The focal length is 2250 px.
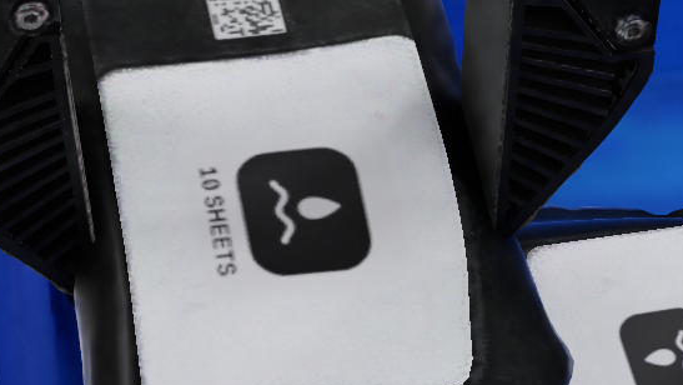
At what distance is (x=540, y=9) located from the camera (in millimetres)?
346

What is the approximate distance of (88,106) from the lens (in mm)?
370

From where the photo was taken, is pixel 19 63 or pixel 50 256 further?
pixel 50 256

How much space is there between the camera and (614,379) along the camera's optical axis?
477 mm

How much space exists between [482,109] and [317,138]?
0.090ft

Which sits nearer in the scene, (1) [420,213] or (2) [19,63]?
(2) [19,63]

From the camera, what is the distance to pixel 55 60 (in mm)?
328

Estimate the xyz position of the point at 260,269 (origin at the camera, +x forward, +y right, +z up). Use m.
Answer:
(0.356, -0.013, -0.012)

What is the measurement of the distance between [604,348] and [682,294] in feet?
0.076

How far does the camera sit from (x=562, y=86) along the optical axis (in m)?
0.357

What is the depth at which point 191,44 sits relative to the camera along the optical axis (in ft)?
1.246

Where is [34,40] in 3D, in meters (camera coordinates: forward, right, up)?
(0.324, -0.044, 0.022)

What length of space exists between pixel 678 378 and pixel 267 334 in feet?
0.504

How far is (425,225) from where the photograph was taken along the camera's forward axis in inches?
14.33

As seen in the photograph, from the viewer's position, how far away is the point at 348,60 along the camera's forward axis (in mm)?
378

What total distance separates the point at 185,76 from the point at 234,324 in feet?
0.154

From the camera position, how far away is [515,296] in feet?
1.219

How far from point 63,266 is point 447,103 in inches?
2.81

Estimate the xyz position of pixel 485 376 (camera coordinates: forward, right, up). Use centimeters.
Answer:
(36.1, 2.3, -3.0)

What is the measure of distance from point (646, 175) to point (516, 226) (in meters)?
0.163
